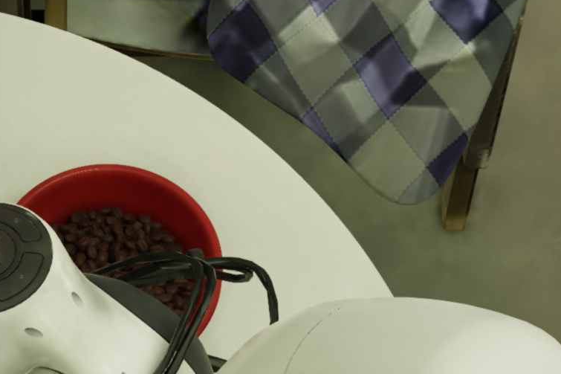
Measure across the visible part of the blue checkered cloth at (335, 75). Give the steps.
True size ≈ 24.1 cm
Edges: (231, 75), (497, 75)
Apparent size = 497 − 231 = 266 px
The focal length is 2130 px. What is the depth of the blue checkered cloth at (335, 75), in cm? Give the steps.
Distance = focal length × true size / apparent size = 2130 × 24.1 / 266 = 193.0 cm
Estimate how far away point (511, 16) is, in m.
1.954
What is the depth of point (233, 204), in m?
1.636
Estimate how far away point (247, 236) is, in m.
1.623
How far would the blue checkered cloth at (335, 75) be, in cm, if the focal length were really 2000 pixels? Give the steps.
Distance = focal length × true size / apparent size = 2000 × 24.1 / 266 = 181.2 cm
